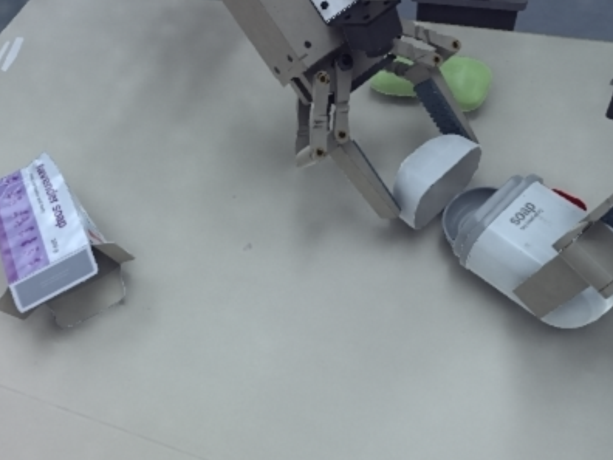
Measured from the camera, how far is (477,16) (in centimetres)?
68.8

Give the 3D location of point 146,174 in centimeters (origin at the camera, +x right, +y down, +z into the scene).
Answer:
(-12.5, -4.3, 43.4)

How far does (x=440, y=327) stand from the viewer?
0.337 metres

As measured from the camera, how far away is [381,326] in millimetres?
342

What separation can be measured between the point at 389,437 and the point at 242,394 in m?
0.088

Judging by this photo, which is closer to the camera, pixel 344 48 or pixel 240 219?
pixel 344 48

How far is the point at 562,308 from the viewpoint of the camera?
0.302 meters

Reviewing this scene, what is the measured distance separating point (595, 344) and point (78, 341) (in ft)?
1.034

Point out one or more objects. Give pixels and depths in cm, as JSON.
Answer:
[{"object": "white soap case lid", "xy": [415, 191], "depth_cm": 34.3}, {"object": "soap box", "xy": [45, 225], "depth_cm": 36.8}]

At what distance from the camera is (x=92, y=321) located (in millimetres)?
366

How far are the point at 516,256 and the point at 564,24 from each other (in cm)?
161.8

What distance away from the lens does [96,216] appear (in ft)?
1.365

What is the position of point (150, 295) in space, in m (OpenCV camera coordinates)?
(-0.105, 0.044, 0.372)

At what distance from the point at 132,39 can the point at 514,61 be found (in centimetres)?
34.7

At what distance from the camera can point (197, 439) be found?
0.316 meters

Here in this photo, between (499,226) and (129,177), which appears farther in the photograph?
(129,177)

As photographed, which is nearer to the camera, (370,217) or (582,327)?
(582,327)

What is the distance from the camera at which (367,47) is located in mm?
313
